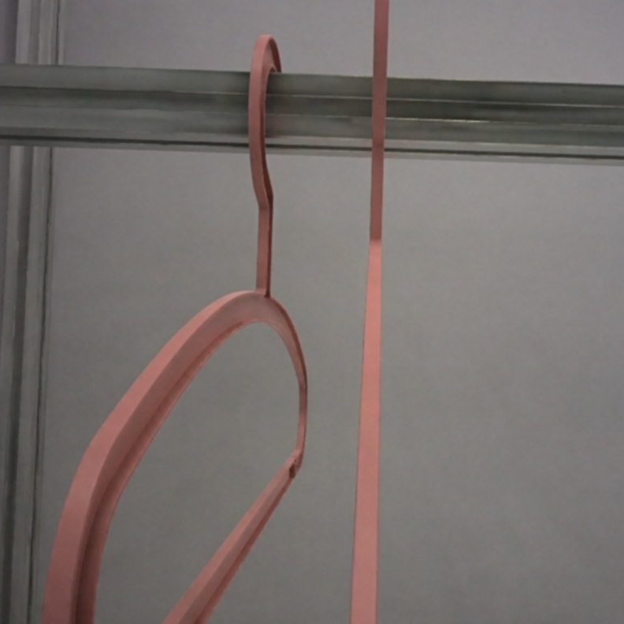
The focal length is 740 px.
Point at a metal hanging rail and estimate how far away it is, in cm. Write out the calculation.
Position in the image: (436, 120)
Opposite edges: (593, 165), (595, 83)
Size in pixels = √((595 − 593)² + (165 − 83)²) = 82 px
Real size ≈ 4.0 cm
Distance = focal length × real size / size in pixels = 740 × 4.0 / 82 = 36.1 cm
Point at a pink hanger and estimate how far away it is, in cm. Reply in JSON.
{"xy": [133, 435], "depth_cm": 16.9}
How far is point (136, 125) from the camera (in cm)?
33.0
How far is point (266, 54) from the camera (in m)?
0.337
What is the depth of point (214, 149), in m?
0.354
